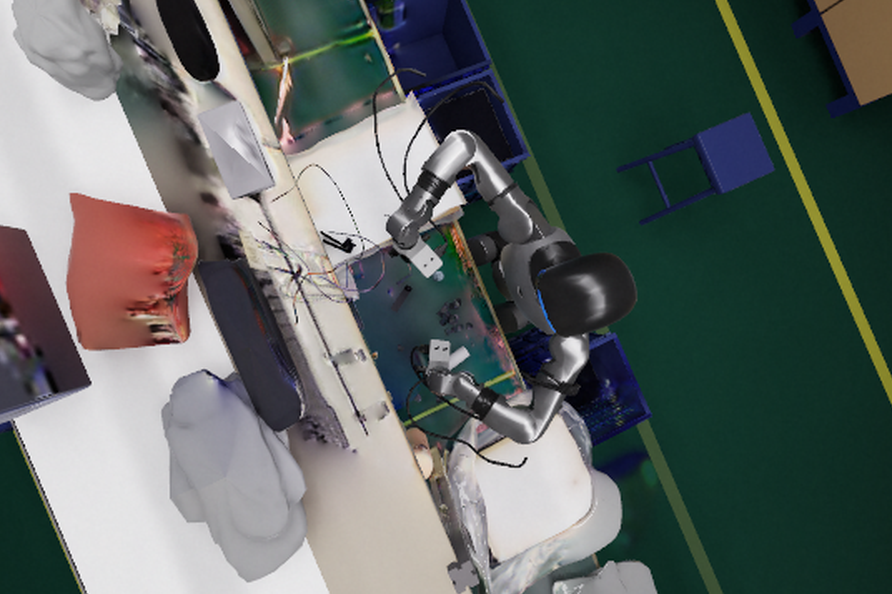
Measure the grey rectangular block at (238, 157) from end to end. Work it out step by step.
Actual size ≈ 14.7 cm
Opposite edges: (217, 106), (254, 194)
Size in the image = √((254 - 217)² + (194 - 106)²) = 95 px
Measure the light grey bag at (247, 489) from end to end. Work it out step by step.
Actual size ≈ 27.4 cm
Opposite edges: (169, 397), (299, 550)
Size in the image = √((299 - 169)² + (550 - 397)²) = 201 px
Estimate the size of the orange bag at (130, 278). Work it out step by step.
Actual size ≈ 18.7 cm
Opposite edges: (128, 347), (133, 206)
Size in the image = √((133 - 128)² + (347 - 206)²) = 141 px
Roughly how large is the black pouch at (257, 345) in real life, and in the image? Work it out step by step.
Actual size ≈ 25.2 cm
Opposite edges: (220, 261), (292, 425)
Size in the image = √((292 - 220)² + (425 - 261)²) = 179 px
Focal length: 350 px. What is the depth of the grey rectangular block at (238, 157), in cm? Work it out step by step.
Depth = focal length × actual size / size in the image = 350 × 14.7 / 95 = 54.2 cm
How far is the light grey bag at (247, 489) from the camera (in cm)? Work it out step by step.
Depth = focal length × actual size / size in the image = 350 × 27.4 / 201 = 47.7 cm
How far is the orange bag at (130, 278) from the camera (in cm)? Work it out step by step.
Depth = focal length × actual size / size in the image = 350 × 18.7 / 141 = 46.4 cm
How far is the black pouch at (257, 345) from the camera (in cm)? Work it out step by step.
Depth = focal length × actual size / size in the image = 350 × 25.2 / 179 = 49.3 cm
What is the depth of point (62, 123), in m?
0.52
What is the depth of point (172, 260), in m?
0.47
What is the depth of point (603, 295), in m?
0.48
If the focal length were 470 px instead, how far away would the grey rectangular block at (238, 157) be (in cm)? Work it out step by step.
Depth = focal length × actual size / size in the image = 470 × 14.7 / 95 = 72.7 cm
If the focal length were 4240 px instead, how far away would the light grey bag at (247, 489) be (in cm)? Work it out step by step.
Depth = focal length × actual size / size in the image = 4240 × 27.4 / 201 = 578.0 cm
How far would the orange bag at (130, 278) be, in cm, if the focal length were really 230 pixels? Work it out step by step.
Depth = focal length × actual size / size in the image = 230 × 18.7 / 141 = 30.5 cm
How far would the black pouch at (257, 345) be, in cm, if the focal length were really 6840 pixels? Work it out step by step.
Depth = focal length × actual size / size in the image = 6840 × 25.2 / 179 = 962.9 cm
